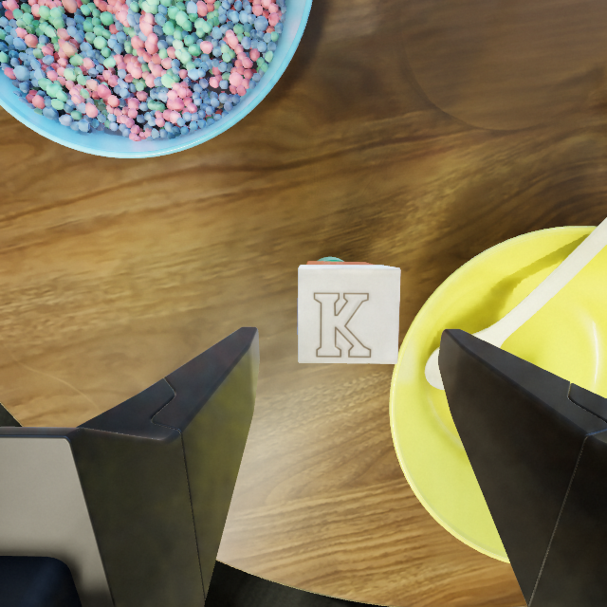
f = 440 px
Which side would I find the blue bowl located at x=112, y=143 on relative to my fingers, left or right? The blue bowl located at x=112, y=143? left.
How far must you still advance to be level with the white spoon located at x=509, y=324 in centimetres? Looks like 11.6 centimeters.
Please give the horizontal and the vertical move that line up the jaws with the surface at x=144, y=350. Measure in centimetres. You'd go 11.6 centimeters to the left and 8.8 centimeters down.
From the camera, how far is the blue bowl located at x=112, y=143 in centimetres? 21.9 centimeters from the camera.
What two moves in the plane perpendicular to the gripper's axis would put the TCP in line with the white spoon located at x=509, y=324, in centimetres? The in-plane displacement from the gripper axis to the white spoon located at x=509, y=324 amounts to 9.8 centimeters to the right and 5.2 centimeters down.
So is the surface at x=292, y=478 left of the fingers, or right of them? I'd say left.
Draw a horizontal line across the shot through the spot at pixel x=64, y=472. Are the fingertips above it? Yep.
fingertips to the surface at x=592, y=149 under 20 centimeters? Nope
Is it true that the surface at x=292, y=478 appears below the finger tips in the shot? Yep.
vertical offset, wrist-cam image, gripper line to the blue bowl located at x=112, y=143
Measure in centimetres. Approximately 3.9 centimeters up.
